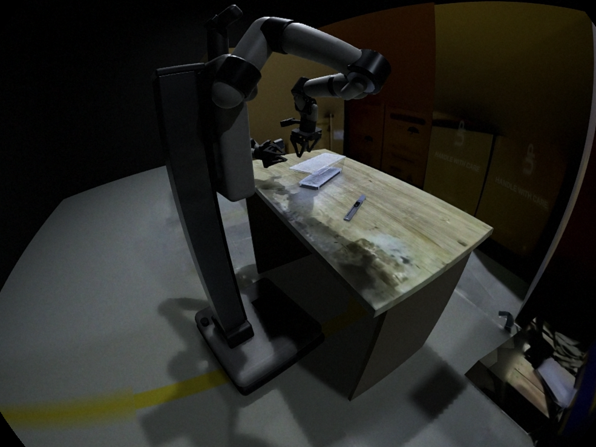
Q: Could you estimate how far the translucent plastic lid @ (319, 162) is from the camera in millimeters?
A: About 991mm
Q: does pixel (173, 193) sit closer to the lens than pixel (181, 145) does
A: No
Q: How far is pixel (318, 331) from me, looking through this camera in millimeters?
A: About 1031mm
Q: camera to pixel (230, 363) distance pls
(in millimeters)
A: About 867mm
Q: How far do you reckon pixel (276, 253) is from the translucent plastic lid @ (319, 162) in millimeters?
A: About 819mm
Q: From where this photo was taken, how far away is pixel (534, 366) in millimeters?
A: About 631mm
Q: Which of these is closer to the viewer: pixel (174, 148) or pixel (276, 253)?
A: Pixel (174, 148)
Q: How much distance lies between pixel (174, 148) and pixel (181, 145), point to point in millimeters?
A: About 20mm
